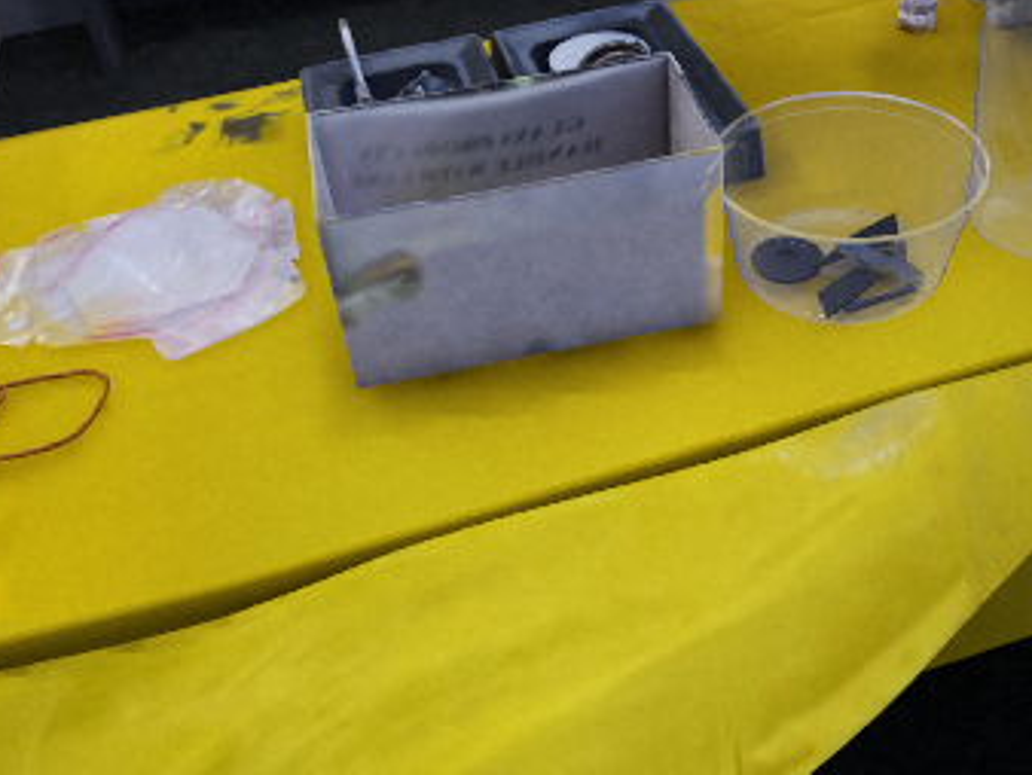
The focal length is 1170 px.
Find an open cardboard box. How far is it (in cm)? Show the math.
Location: (450, 279)
Opposite edges: (324, 253), (723, 177)
Size in the image = sqrt((723 - 324)^2 + (253 - 177)^2) = 406 px
Physical size: about 18.6 cm
Depth = focal length * physical size / size in the image = 1170 * 18.6 / 406 = 53.6 cm
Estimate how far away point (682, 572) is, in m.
0.517
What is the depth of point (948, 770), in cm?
121.7
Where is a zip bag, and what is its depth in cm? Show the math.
Location: (251, 309)
Opposite edges: (156, 349), (299, 271)
Size in the image = sqrt((299 - 156)^2 + (349 - 271)^2) = 163 px
Physical size: about 9.0 cm
Depth = focal length * physical size / size in the image = 1170 * 9.0 / 163 = 64.6 cm
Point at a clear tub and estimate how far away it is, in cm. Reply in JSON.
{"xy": [832, 147], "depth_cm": 64.7}
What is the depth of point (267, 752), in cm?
47.5
